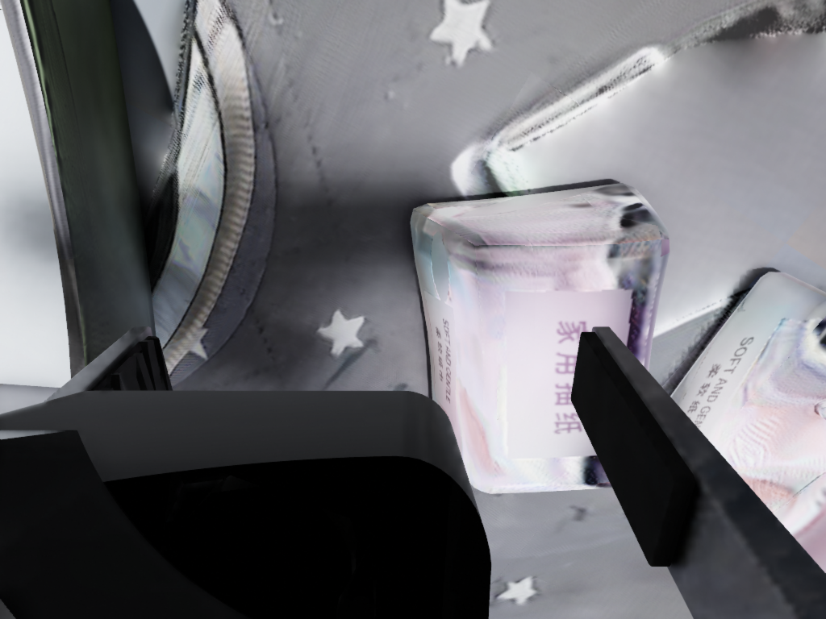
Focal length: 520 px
Prompt: Quick one: is the spot at pixel (118, 197) leftward of the tool tip? True or false?
Response: True

Prompt: For the fingers to point straight at the spot at pixel (719, 21), how much horizontal and vertical travel is needed, in cm?
Response: 13.2 to the right, 8.1 up

Prompt: In gripper-forward terms, how far away is the spot at pixel (719, 21) from the tips, in cm?
Response: 13.1

Prompt: Relative to the gripper, how far over to the left or right is the spot at pixel (494, 277), in cm?
Response: 3.9 to the right

